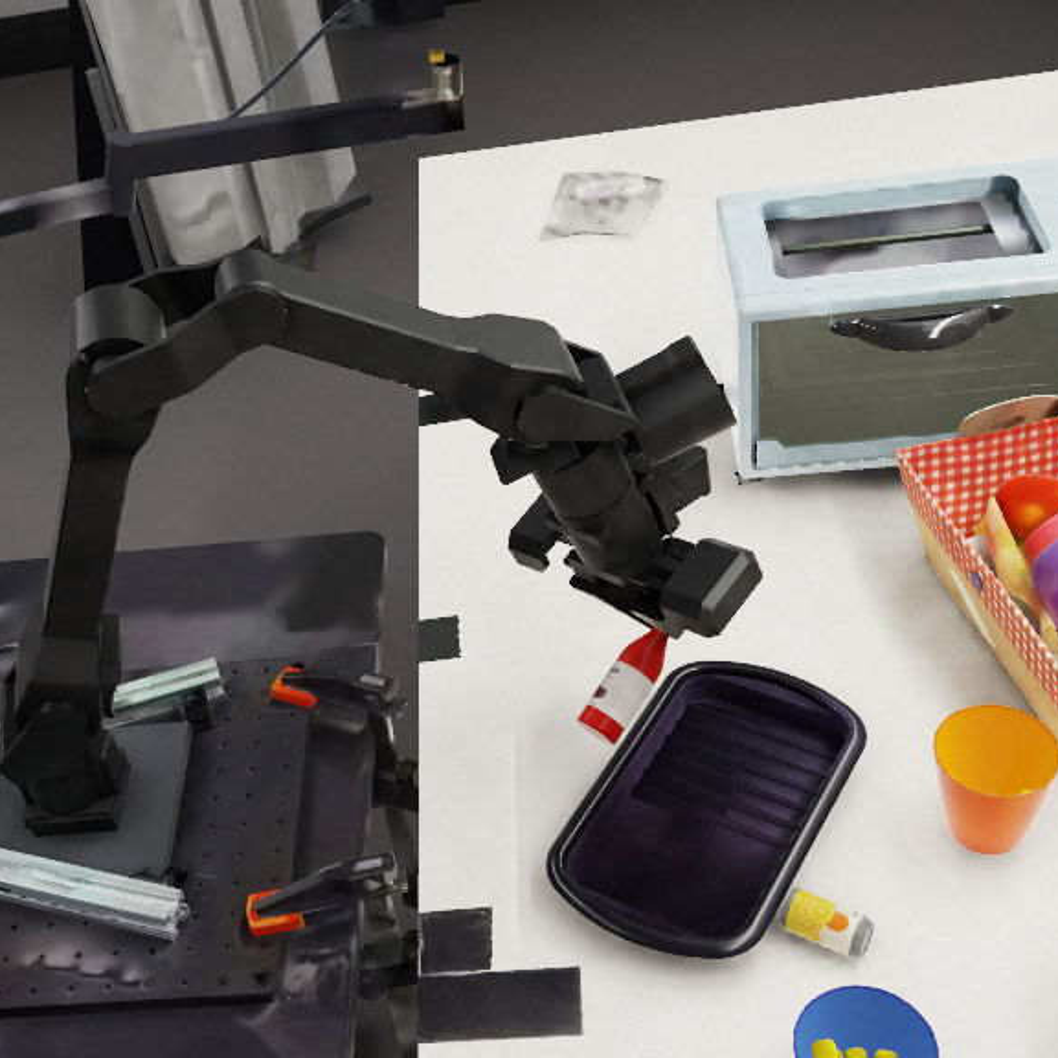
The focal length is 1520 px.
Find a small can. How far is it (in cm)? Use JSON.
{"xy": [836, 934], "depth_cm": 96.2}
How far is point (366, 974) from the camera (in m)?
1.054
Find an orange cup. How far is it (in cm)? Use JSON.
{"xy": [970, 741], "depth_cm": 102.7}
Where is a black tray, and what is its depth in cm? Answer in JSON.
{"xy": [629, 864], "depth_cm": 105.1}
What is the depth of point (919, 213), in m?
1.312
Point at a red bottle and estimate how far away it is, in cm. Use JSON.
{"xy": [619, 709], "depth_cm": 105.9}
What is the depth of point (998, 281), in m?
1.163
